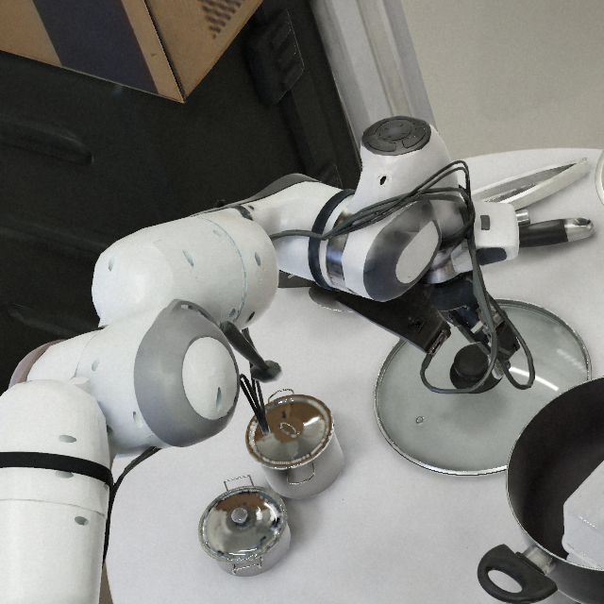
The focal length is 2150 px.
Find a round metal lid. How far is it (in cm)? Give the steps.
Position in the image: (308, 418)
Opposite edges: (246, 431), (333, 431)
Size in pixels = 333 - 246 = 87 px
True size ≈ 9.9 cm
Depth = focal length * true size / size in pixels = 2150 * 9.9 / 87 = 244.7 cm
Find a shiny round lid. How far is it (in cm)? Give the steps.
Position in the image: (231, 526)
Opposite edges: (213, 553), (272, 494)
Size in pixels = sqrt((272 - 213)^2 + (553 - 494)^2) = 83 px
True size ≈ 9.2 cm
Depth = focal length * true size / size in pixels = 2150 * 9.2 / 83 = 238.3 cm
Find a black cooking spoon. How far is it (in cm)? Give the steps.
Position in the image: (544, 233)
Opposite edges: (554, 220), (558, 244)
Size in pixels = sqrt((558 - 554)^2 + (244 - 220)^2) = 24 px
True size ≈ 2.9 cm
Depth = focal length * true size / size in pixels = 2150 * 2.9 / 24 = 259.8 cm
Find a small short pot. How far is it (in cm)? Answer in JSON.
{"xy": [240, 570], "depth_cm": 231.3}
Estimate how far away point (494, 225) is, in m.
2.192
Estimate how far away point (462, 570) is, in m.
2.258
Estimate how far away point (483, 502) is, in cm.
230.7
